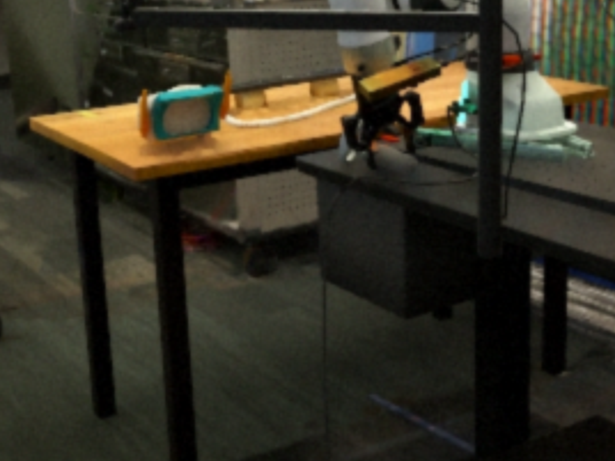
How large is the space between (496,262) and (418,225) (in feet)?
0.67

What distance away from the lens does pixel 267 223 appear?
11.464 ft

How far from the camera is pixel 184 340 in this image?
2185mm

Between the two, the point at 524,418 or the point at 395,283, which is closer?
the point at 395,283

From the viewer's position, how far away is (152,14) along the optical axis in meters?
1.73

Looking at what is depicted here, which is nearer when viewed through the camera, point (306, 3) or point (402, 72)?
point (402, 72)

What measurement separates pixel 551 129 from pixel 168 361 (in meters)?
0.87

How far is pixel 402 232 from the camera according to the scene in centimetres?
182.2

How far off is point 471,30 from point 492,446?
36.29 inches

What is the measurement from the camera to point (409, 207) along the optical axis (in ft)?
5.79

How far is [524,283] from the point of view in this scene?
2.04 meters

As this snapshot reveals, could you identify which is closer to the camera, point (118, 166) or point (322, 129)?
point (118, 166)

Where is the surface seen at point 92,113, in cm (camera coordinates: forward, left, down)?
(249.5, 48.8, -26.7)

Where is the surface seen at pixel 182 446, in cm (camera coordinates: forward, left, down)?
(224.1, 25.2, 43.4)

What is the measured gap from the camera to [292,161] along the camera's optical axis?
2231 millimetres

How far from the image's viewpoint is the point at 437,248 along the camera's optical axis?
6.122 feet

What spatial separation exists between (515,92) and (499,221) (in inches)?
15.48
